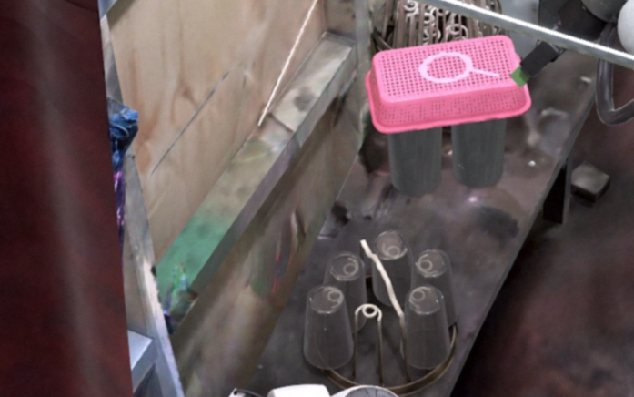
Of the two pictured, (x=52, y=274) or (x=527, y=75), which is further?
(x=527, y=75)

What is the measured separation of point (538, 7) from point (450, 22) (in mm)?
168

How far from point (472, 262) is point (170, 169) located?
52.9 cm

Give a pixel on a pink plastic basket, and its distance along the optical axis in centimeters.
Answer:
(377, 81), 265.4 centimeters

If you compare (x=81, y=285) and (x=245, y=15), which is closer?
(x=81, y=285)

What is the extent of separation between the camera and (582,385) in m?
3.147

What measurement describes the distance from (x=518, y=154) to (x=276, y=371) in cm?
55.7

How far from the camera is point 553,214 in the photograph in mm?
3366

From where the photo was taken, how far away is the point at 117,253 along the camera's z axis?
105.7 centimetres

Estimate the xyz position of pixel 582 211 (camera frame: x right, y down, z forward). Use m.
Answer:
(0.506, 0.025, 3.394)

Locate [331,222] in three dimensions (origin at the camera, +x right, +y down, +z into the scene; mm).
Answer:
(23, 38, 2797)

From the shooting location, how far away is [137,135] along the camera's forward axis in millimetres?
2344

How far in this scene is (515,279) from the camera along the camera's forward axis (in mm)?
3303

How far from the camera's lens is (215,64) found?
97.95 inches

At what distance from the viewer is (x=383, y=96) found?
2633 millimetres

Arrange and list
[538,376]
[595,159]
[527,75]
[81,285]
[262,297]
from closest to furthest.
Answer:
[81,285], [527,75], [262,297], [538,376], [595,159]

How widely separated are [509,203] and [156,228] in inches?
24.00

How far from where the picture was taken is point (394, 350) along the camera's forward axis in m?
2.634
